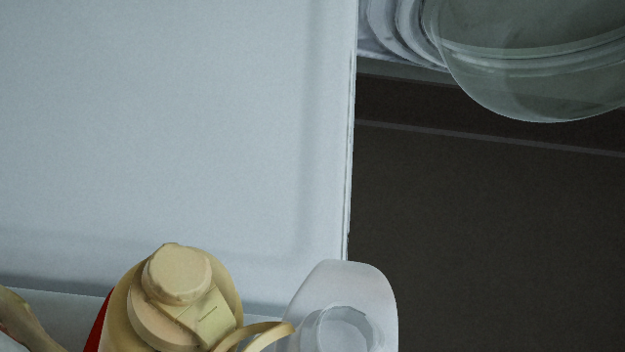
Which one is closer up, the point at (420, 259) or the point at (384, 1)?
Pretty sure it's the point at (384, 1).
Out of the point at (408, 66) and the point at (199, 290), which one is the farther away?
The point at (408, 66) lies farther out.
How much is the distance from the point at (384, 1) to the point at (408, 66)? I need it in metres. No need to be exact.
Roughly 0.4 metres.
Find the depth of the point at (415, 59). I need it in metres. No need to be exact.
Estimated at 2.4 metres.
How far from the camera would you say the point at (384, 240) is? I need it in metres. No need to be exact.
Somewhere near 2.7 metres.
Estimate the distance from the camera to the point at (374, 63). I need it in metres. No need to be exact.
It's 2.7 metres away.
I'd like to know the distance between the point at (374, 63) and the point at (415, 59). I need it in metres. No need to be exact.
approx 0.3 metres
